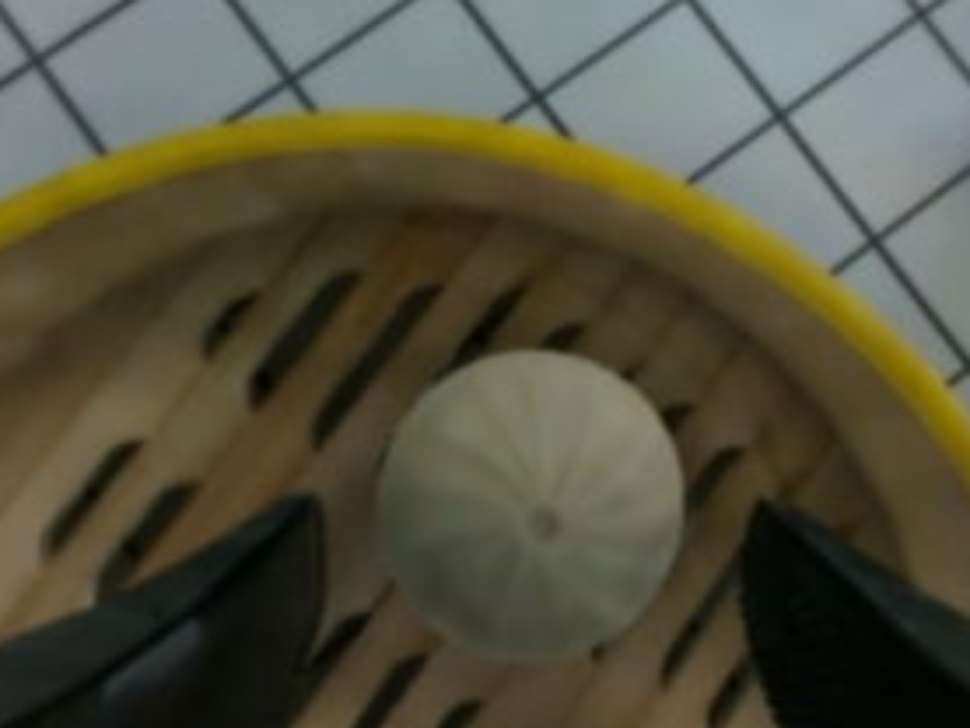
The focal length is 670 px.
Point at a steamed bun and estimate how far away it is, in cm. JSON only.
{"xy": [470, 530], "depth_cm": 9.6}
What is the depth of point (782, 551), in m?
0.10
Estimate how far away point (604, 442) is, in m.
0.10
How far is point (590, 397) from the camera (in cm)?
10.4
